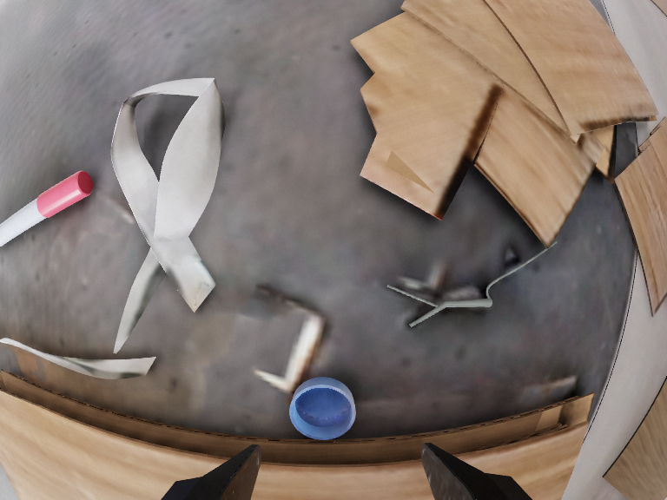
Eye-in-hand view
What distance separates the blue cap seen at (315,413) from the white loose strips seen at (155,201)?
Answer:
Close to 13.4 cm.
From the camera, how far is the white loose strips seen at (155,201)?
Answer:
Its depth is about 13.4 cm.
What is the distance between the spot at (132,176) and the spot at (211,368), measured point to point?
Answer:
Around 10.5 cm.
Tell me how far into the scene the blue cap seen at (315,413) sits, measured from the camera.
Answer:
13.6 cm or so.
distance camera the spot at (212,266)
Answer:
Depth: 14.0 cm.
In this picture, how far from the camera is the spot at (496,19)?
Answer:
The depth is 12.9 cm.
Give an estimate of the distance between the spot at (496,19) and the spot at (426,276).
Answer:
approx 16.5 cm
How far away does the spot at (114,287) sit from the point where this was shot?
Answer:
Approximately 13.9 cm.
